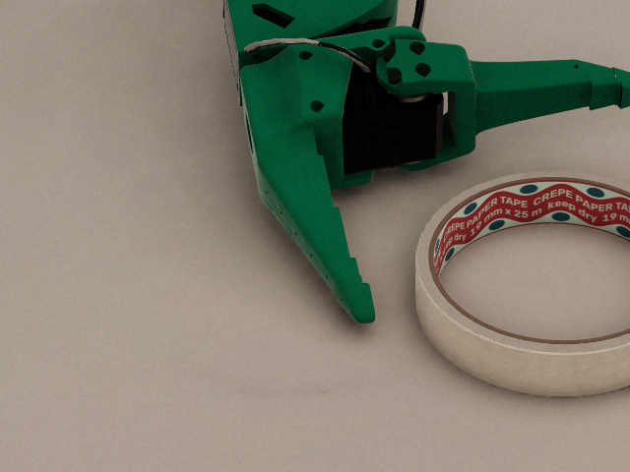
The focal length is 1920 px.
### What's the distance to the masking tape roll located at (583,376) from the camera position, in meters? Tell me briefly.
Its depth is about 0.586 m.

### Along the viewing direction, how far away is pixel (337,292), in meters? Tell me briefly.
0.618 m, roughly.

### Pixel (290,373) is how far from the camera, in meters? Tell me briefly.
Its depth is about 0.606 m.

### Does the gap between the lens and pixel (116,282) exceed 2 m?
No.

